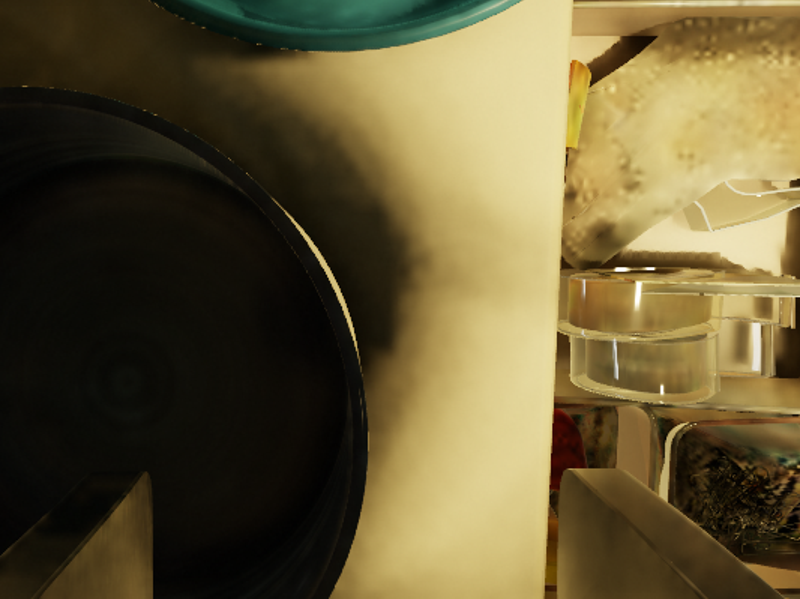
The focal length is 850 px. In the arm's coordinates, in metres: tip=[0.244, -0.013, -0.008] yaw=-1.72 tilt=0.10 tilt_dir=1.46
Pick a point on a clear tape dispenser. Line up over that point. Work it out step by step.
Clear tape dispenser: at (707, 353)
Where the gripper would land: (392, 397)
Offset right in the image ≈ 0.109 m
Offset up in the image ≈ -0.010 m, ignoring height (the point only appears above the landing spot because of the viewpoint)
Image right, in the arm's axes = (cos(yaw), sin(yaw)) = (cos(-1.72), sin(-1.72)) = (-0.149, -0.989)
Image up, in the arm's axes = (-sin(yaw), cos(yaw)) = (0.989, -0.149)
Move = offset right × image right + offset up × image up = 0.109 × (-0.149, -0.989) + (-0.010) × (0.989, -0.149) = (-0.026, -0.106) m
New position = tip + move = (0.244, -0.013) + (-0.026, -0.106) = (0.218, -0.119) m
Length of the move = √((-0.026)² + (-0.106)²) = 0.109 m
Already lined up (within 0.02 m)? 0.109 ≥ 0.02, so no
